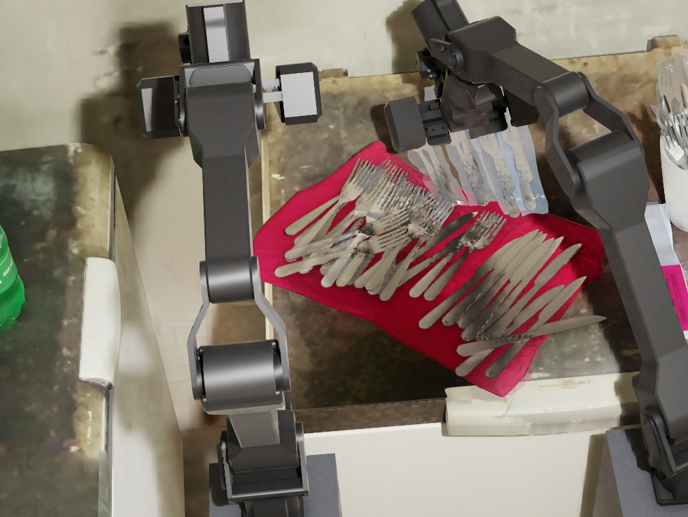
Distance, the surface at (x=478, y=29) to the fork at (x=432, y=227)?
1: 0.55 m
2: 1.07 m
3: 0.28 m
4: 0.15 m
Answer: 3
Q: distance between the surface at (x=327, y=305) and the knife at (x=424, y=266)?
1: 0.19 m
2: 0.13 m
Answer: 2
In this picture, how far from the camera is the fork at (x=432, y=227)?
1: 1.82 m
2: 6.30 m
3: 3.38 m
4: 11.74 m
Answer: 1
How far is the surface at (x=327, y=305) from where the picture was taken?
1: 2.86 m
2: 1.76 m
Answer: 2
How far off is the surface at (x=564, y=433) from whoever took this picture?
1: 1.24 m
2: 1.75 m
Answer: 2
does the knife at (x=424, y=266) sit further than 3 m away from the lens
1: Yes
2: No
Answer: 2
